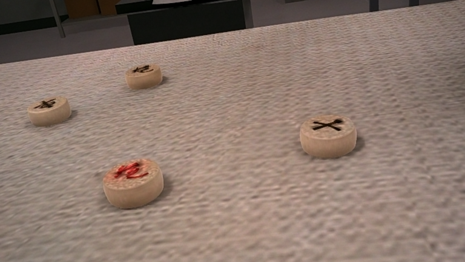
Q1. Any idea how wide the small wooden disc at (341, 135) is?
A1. 25 mm

